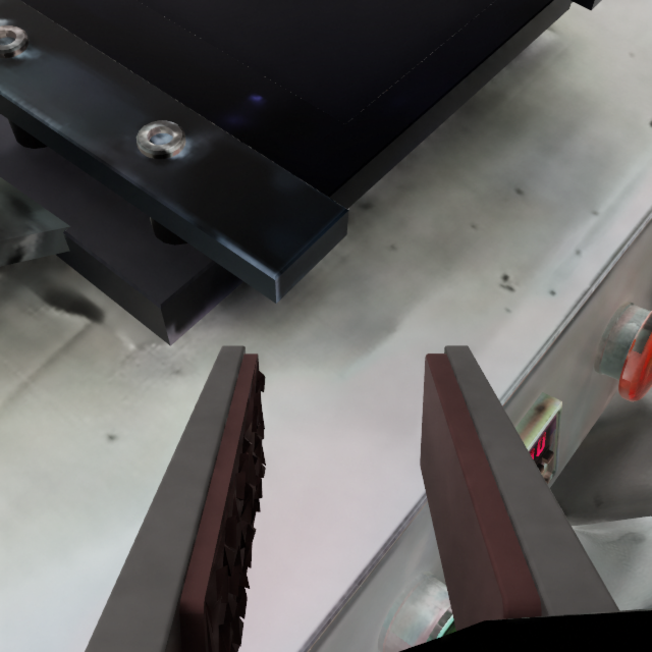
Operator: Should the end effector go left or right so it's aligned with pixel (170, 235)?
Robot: Confirmed: left.
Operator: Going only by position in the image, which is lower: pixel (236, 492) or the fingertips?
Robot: In the image, pixel (236, 492) appears lower than the fingertips.
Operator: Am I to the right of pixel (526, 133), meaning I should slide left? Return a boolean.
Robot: False
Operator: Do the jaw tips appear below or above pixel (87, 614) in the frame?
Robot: The jaw tips appear above pixel (87, 614) in the frame.
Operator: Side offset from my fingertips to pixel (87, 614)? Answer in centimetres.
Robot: 6.4 cm to the left to line up with pixel (87, 614).
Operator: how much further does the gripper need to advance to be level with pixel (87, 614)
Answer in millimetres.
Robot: Estimated 53 mm.
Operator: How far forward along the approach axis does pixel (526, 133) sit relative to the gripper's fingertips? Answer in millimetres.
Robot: Around 201 mm to go.
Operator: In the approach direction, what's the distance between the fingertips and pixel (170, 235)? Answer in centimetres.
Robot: About 12.2 cm along the axis.
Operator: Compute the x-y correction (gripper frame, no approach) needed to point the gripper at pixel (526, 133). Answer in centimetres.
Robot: To line the gripper up with pixel (526, 133) in its own frame, it should move 7.5 cm to the right and 1.8 cm up.
